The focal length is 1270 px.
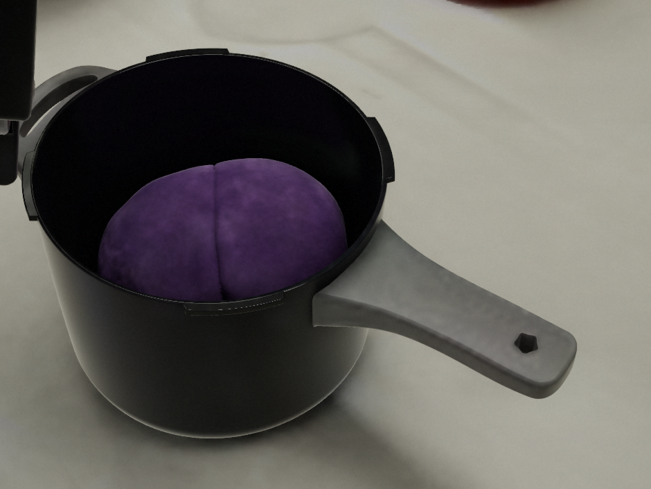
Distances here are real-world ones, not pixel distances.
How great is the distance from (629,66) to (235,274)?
0.25m

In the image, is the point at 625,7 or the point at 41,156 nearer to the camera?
the point at 41,156

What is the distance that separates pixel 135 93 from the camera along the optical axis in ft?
1.46

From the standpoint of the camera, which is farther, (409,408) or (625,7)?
(625,7)

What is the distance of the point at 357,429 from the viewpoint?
43.5cm

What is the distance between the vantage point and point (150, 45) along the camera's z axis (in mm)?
594

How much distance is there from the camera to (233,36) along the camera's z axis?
1.961ft

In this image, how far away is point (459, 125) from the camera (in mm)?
548

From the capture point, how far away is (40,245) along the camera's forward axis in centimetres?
50.2

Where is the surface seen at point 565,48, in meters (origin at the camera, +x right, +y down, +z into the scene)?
(0.110, -0.090, 0.585)

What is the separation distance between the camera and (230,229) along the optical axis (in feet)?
1.37

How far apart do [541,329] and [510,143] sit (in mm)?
179

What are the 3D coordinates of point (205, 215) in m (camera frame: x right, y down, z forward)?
(-0.040, -0.010, 0.420)

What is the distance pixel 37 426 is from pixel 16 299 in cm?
6.2

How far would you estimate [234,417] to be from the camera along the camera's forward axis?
0.41 m

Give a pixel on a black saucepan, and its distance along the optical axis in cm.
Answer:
(399, 293), 38.1 cm

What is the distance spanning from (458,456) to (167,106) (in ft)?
0.52

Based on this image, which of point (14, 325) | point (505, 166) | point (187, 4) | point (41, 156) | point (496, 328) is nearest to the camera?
point (496, 328)
